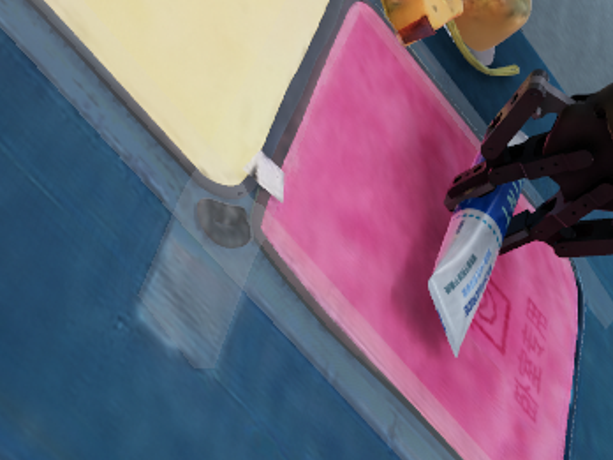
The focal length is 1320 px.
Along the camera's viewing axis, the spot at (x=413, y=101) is nine hundred millimetres out.
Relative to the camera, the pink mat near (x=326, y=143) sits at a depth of seven hundred eighty-nine millimetres.
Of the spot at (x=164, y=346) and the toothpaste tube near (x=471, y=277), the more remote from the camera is the toothpaste tube near (x=471, y=277).
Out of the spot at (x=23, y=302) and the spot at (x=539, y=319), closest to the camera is the spot at (x=23, y=302).
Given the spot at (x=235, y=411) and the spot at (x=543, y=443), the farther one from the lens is the spot at (x=543, y=443).
